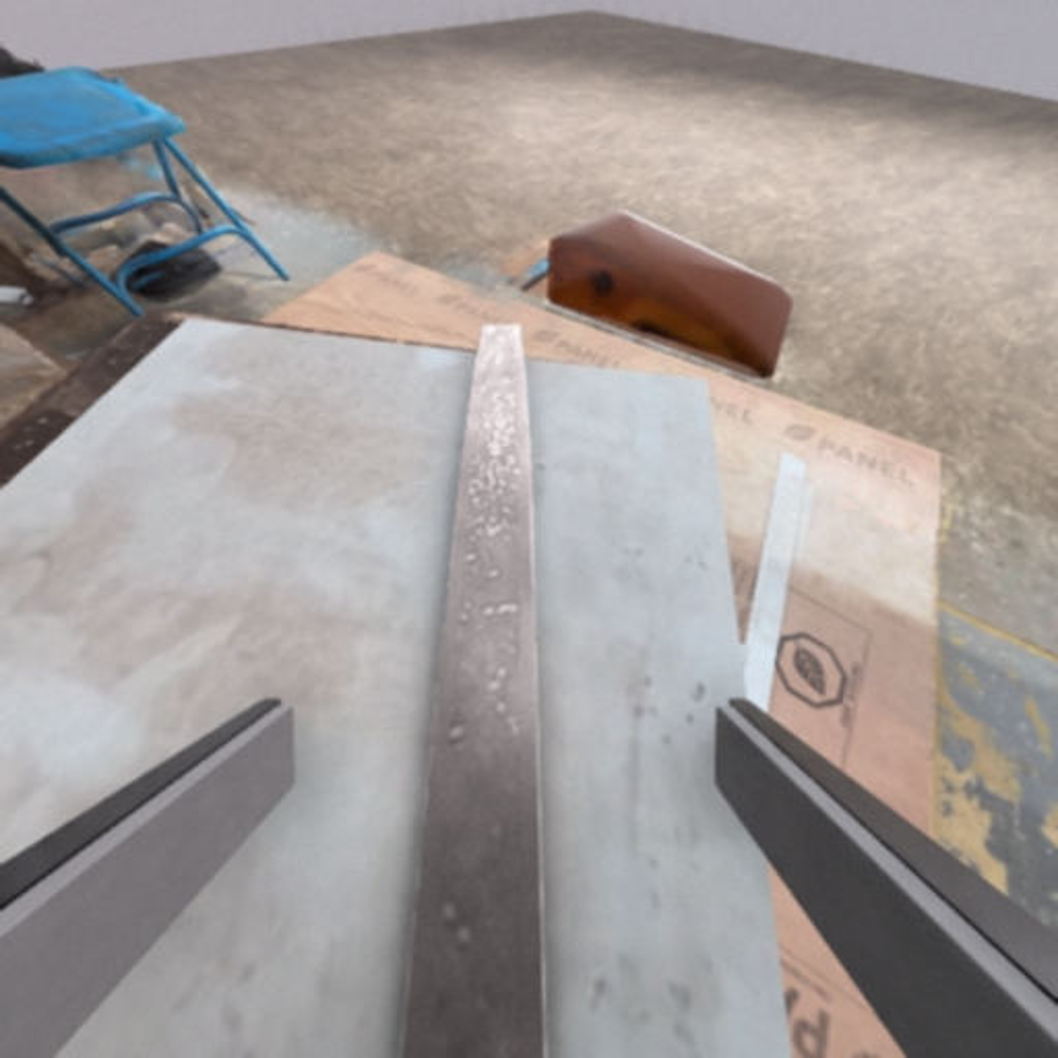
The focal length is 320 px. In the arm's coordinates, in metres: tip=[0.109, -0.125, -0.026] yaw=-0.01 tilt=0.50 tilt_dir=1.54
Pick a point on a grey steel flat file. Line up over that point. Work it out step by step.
Grey steel flat file: pixel (482, 691)
Spot straight below the gripper: (508, 735)
Offset right in the picture ~ -0.007 m
Offset up in the picture ~ 0.010 m
Picture right, in the arm's axes = (cos(yaw), sin(yaw)) = (cos(-0.01), sin(-0.01)) = (1.000, -0.010)
Picture up, in the arm's axes = (-sin(yaw), cos(yaw)) = (0.010, 1.000)
Move = offset right * picture right + offset up * picture up = -0.007 * (1.000, -0.010) + 0.010 * (0.010, 1.000) = (-0.007, 0.010) m
New position = tip + move = (0.109, -0.125) + (-0.007, 0.010) = (0.102, -0.115) m
Distance to move = sqrt((-0.007)**2 + 0.010**2) = 0.012 m
Lined up before moving (within 0.02 m)? 0.012 < 0.02, so yes
